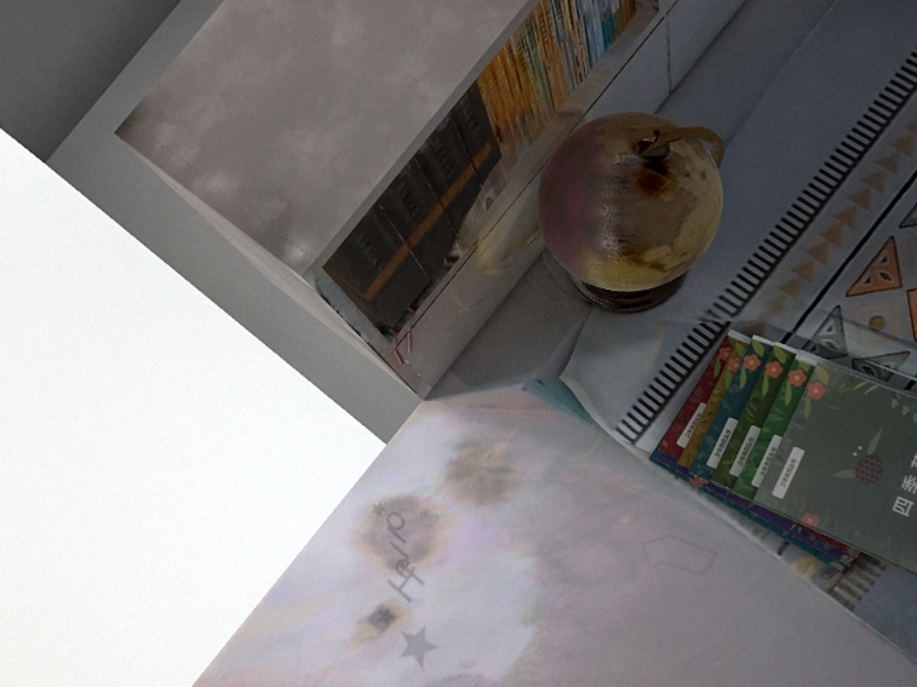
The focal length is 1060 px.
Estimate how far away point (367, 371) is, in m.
2.162
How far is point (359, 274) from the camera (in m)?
1.039
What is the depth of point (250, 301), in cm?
229.9
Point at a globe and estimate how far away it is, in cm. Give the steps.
Location: (657, 178)
Edges: (537, 187), (715, 233)
Span in the image = √((715 - 537)² + (233 - 187)²) = 184 px
Actual span ≈ 18.9 cm
Distance from the camera = focal length · actual span / span in the image = 1060 · 18.9 / 184 = 108.9 cm
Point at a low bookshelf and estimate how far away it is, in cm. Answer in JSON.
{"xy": [511, 238], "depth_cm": 125.1}
